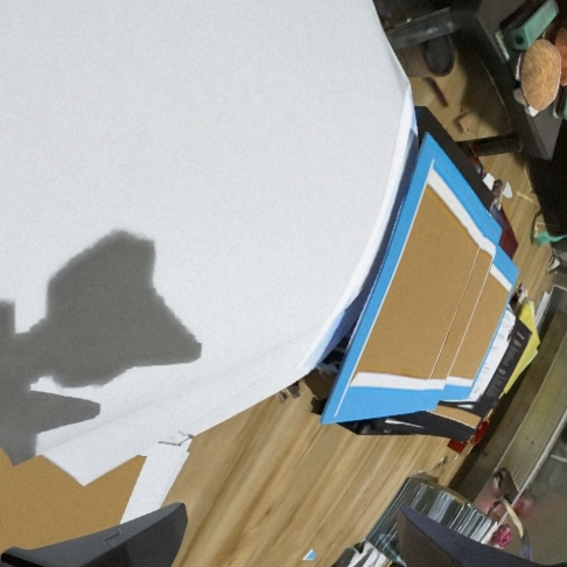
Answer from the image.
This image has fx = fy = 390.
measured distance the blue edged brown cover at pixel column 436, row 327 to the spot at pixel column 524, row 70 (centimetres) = 25.6
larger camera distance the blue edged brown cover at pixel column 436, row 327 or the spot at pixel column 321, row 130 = blue edged brown cover at pixel column 436, row 327
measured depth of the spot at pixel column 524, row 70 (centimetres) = 22.3
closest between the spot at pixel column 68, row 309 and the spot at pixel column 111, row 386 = spot at pixel column 68, row 309
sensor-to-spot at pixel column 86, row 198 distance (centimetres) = 13.0
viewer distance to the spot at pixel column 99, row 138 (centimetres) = 12.5
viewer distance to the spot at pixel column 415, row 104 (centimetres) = 49.5
